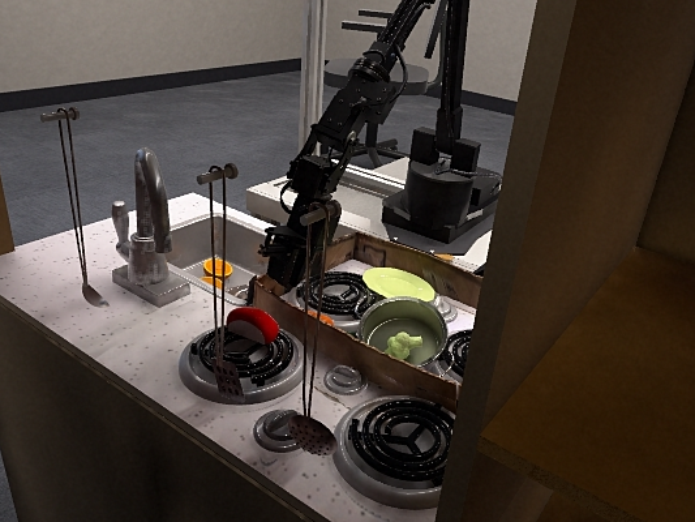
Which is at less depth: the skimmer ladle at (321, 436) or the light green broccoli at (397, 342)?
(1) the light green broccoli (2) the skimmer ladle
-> 2
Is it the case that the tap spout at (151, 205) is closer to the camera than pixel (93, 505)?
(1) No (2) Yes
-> 2
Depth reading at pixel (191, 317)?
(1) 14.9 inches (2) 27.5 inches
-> 2
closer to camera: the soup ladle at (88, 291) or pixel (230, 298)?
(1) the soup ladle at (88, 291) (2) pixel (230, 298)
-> 1
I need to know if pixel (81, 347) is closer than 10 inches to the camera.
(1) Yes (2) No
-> 2
